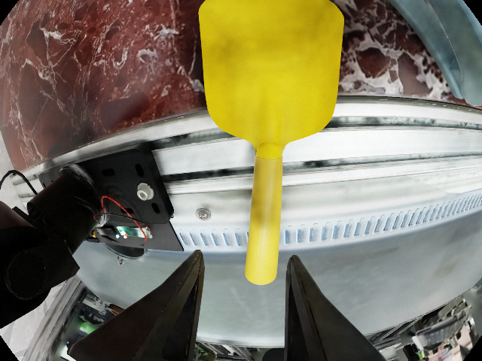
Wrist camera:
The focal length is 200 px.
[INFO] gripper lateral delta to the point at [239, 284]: left: 1 cm
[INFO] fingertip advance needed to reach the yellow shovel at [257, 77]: 5 cm
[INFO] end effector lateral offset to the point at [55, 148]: left: 22 cm
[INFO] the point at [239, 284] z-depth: 22 cm
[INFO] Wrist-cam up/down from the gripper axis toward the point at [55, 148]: up
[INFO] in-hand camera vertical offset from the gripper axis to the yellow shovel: up: 9 cm
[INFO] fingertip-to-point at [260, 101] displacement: right: 0 cm / up: 7 cm / forward: 5 cm
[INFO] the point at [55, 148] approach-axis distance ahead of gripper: 7 cm
